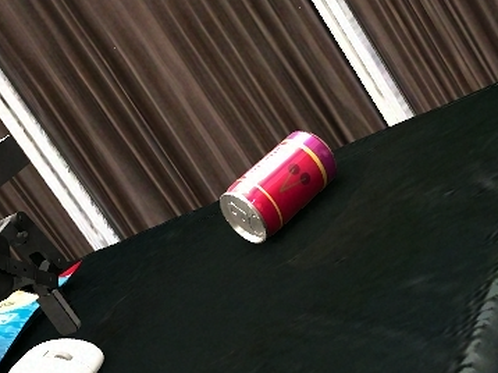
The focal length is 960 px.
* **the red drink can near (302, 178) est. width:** 50 mm.
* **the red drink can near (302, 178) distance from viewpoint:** 751 mm.
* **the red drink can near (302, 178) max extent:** 100 mm.
